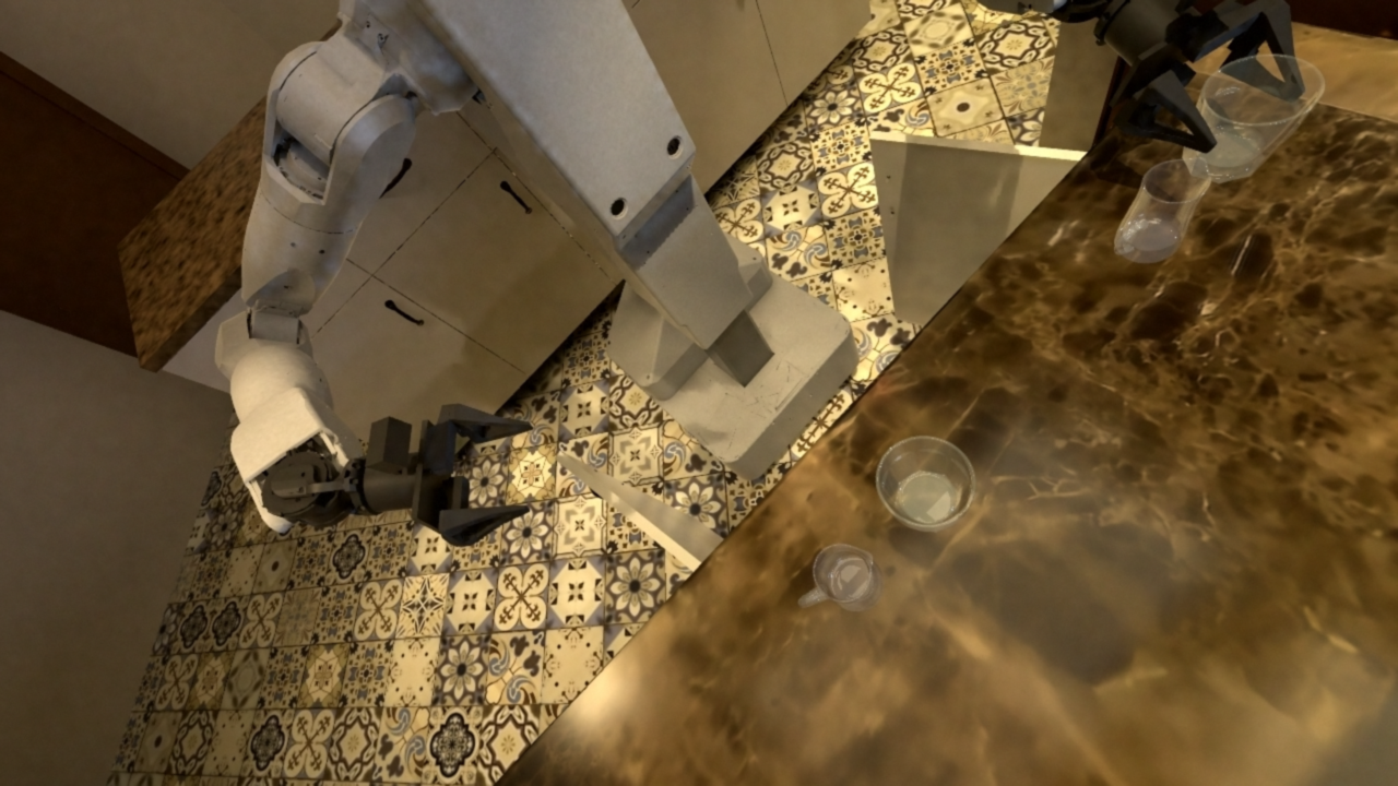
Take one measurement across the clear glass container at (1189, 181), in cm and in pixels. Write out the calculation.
True size: about 5.4 cm
Edge pixels: (1137, 194), (1191, 221)
Size in pixels = sqrt((1191 - 1137)^2 + (221 - 194)^2) = 60 px
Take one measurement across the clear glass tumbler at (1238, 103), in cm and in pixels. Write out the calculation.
True size: about 8.2 cm
Edge pixels: (1206, 78), (1284, 140)
Size in pixels = sqrt((1284 - 1206)^2 + (140 - 78)^2) = 100 px
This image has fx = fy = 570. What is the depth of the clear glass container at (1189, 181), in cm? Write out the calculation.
Depth = focal length * true size / size in pixels = 570 * 5.4 / 60 = 51.3 cm
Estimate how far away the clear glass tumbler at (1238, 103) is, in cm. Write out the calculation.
Depth = focal length * true size / size in pixels = 570 * 8.2 / 100 = 46.7 cm
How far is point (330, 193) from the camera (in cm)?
66.2
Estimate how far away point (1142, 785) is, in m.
0.421
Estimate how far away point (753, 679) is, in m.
0.549
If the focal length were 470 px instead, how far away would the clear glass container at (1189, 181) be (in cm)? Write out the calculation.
Depth = focal length * true size / size in pixels = 470 * 5.4 / 60 = 42.3 cm
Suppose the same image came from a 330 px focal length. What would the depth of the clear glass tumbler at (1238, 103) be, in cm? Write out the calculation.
Depth = focal length * true size / size in pixels = 330 * 8.2 / 100 = 27.1 cm
